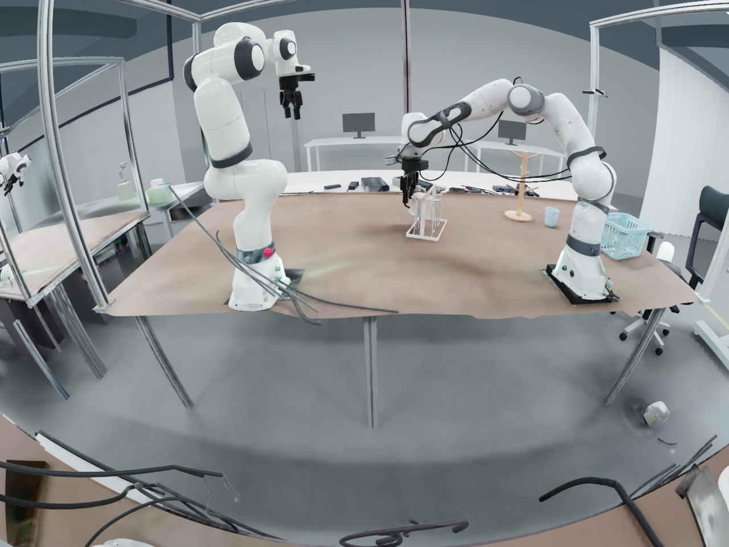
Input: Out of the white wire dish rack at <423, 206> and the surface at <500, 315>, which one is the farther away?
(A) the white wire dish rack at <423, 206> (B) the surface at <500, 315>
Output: (A)
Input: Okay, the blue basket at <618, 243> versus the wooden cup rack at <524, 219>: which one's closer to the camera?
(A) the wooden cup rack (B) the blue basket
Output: (B)
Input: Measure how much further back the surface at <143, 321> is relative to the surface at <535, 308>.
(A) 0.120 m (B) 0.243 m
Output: (B)
